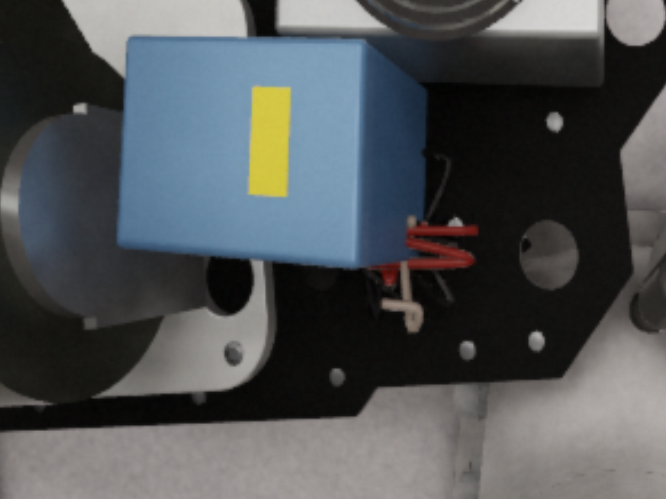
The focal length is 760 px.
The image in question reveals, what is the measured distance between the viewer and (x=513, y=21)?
22.7cm

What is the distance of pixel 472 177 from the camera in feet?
1.043

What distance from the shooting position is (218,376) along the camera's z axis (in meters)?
0.350

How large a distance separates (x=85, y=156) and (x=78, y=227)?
0.084ft

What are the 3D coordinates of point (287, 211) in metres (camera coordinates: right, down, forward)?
(-0.014, -0.013, 0.250)

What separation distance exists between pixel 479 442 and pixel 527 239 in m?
0.116

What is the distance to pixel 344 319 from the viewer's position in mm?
340

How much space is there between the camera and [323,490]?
1.556 ft

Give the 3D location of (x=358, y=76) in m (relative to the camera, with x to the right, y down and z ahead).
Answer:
(0.009, -0.056, 0.241)

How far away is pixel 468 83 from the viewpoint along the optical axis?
31.7 cm

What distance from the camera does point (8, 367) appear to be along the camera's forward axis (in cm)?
25.0

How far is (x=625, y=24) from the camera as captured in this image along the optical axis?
40.4 centimetres

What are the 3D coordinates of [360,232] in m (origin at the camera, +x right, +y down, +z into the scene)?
(0.010, -0.006, 0.243)

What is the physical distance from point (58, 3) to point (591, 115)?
0.691 ft

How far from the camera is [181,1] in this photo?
354 mm

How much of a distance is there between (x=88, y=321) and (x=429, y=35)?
15.5cm

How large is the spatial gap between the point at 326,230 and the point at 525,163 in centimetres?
10.9

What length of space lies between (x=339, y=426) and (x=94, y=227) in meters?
0.238
